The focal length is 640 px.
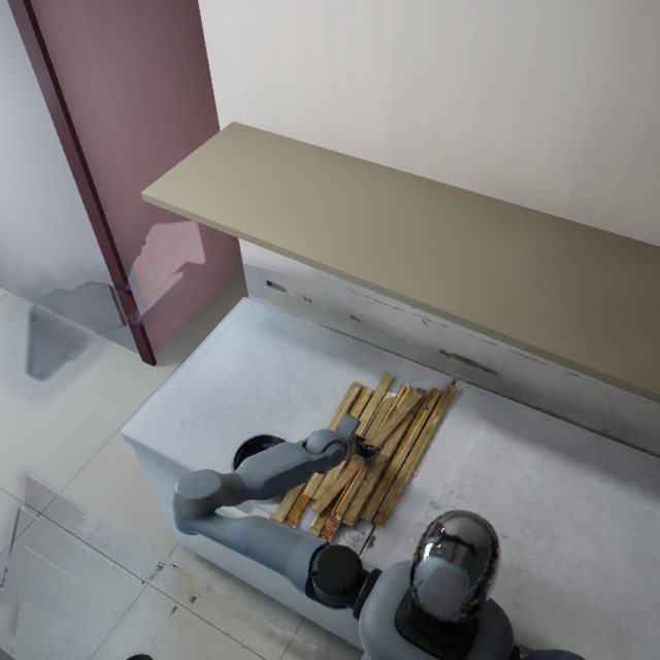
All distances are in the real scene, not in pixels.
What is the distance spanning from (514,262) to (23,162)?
2120 millimetres

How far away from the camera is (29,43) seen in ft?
6.86

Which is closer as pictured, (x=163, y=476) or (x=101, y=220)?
(x=163, y=476)

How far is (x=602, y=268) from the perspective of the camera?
1.48m

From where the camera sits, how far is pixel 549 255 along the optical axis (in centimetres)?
151.7

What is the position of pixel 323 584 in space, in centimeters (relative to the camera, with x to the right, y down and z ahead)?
(-1.3, 48.4, 122.6)

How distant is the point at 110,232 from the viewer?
2.66 meters

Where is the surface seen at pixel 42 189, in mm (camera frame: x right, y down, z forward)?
(-1213, -595, 2719)

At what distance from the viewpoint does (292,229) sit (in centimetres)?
160.8

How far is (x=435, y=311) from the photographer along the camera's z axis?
141.9cm

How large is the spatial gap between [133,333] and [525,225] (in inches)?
83.61

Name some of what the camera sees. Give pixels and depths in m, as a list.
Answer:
- light brown wooden stick (352, 471): 1.831 m
- wooden slat (366, 435): 1.931 m

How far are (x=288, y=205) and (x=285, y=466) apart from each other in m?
0.67

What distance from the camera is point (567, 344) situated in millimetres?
1327

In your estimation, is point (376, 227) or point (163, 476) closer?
point (376, 227)

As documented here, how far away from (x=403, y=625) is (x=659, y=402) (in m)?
0.65

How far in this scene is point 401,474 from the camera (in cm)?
184.5

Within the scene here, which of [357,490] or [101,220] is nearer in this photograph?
[357,490]
